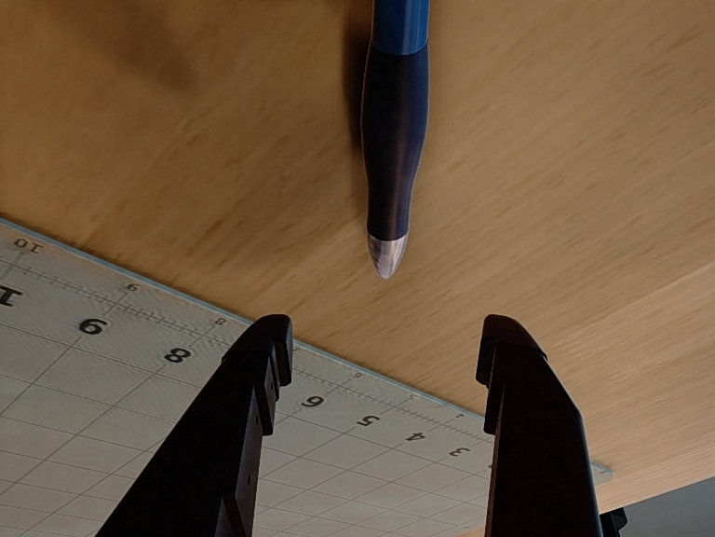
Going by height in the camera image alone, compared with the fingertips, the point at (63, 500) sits lower.
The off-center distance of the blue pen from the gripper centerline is 6 millimeters right.
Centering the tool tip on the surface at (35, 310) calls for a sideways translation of 82 millimeters left.
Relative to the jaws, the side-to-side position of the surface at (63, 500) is 121 millimeters left.
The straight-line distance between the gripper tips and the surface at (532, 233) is 61 millimeters.
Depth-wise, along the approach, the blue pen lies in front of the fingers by 18 millimeters.
